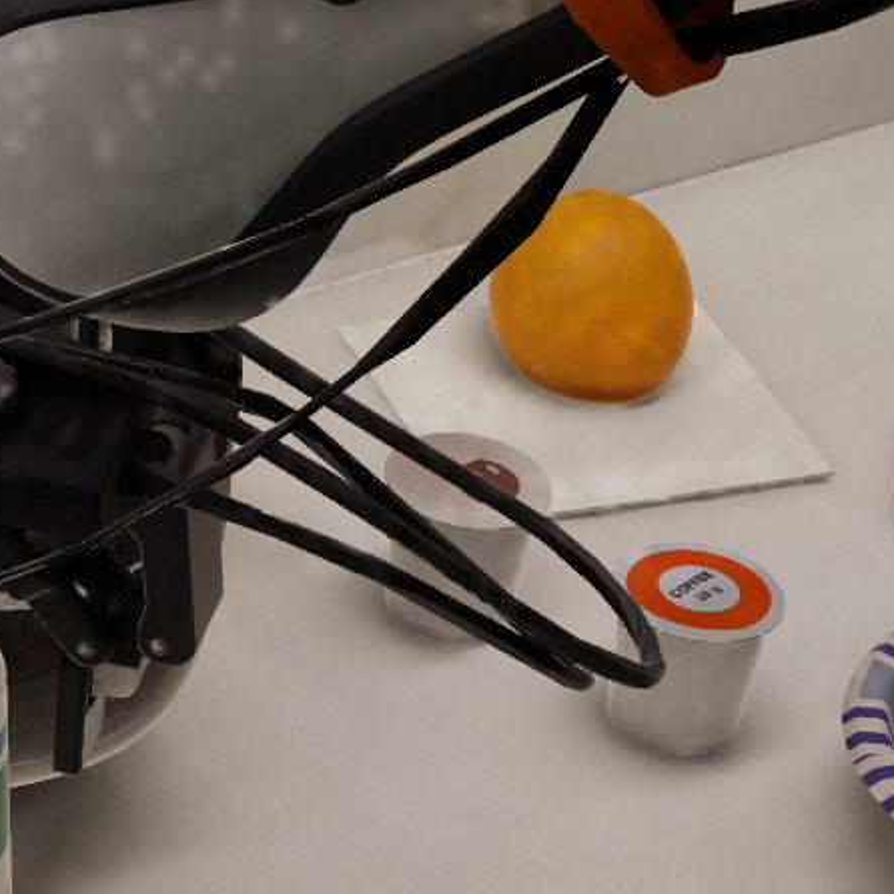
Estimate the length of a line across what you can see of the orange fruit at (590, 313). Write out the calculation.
Real size ≈ 6.5 cm
Endpoints: (531, 382), (665, 227)
Size in the image = √((665 − 531)² + (382 − 227)²) = 205 px
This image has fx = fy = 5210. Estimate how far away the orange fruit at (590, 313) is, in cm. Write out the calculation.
Depth = focal length × real size / size in the image = 5210 × 6.5 / 205 = 165.2 cm
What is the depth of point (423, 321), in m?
0.998
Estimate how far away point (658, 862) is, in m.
1.454
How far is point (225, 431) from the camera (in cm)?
112.3
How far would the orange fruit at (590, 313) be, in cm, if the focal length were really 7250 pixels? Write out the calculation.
Depth = focal length × real size / size in the image = 7250 × 6.5 / 205 = 229.9 cm
